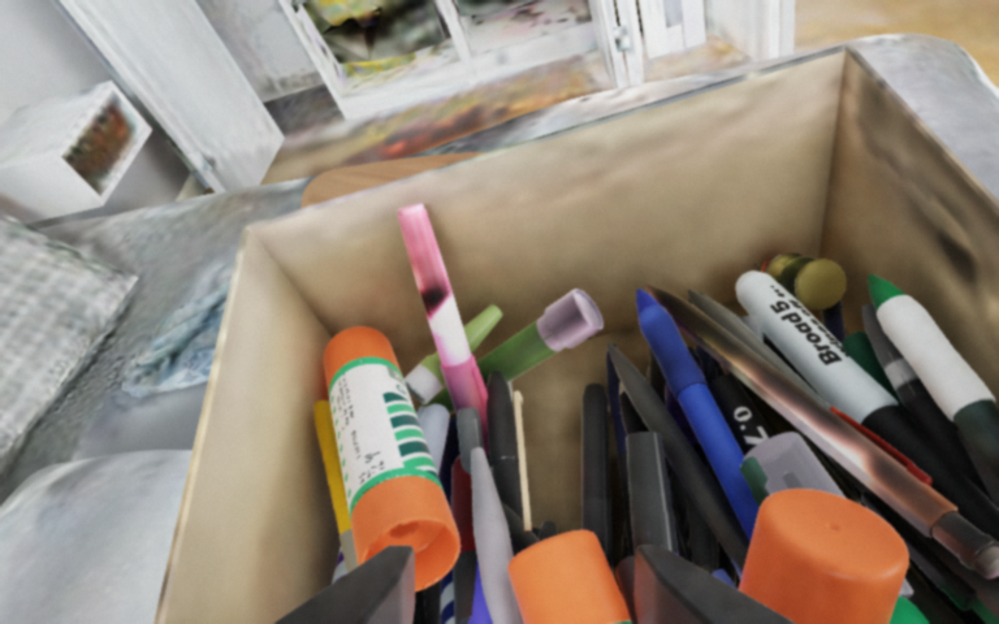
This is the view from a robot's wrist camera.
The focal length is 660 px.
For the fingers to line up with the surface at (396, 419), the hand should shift 1.4 in to the left.
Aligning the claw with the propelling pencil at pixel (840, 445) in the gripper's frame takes 3.1 in to the right and 0.1 in up.
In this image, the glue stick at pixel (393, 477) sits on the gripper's left.
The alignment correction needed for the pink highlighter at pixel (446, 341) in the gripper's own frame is 0.9 in to the left and 0.7 in up.
